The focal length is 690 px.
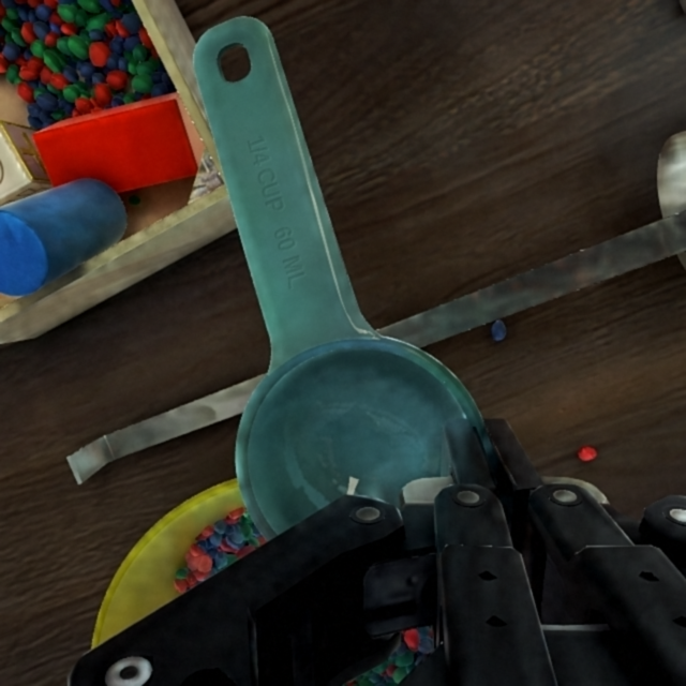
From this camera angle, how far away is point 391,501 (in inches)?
7.60

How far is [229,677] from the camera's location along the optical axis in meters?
0.08

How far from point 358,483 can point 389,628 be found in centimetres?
7.9

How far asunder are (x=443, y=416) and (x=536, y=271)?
9.2 cm

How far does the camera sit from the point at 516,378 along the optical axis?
0.30m

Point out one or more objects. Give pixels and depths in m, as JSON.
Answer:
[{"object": "gravel", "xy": [83, 15], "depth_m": 0.285}, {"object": "pebbles", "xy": [105, 58], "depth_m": 0.286}, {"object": "teal measuring scoop", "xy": [322, 381], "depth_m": 0.191}, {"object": "metal ladle", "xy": [668, 229], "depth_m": 0.237}]

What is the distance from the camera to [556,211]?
288 millimetres

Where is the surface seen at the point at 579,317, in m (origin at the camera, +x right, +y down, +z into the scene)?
(0.100, -0.011, 0.292)

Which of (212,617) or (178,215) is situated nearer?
(212,617)

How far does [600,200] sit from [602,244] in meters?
0.05

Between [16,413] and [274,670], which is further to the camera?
[16,413]

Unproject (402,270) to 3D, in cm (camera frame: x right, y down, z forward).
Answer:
(2.6, -3.1, 29.9)

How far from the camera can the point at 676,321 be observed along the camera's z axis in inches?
11.32

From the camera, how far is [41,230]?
220 mm

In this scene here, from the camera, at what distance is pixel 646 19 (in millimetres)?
276

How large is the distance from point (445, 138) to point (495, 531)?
0.21m

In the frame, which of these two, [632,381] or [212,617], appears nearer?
[212,617]

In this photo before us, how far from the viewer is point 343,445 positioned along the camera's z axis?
19.7 cm
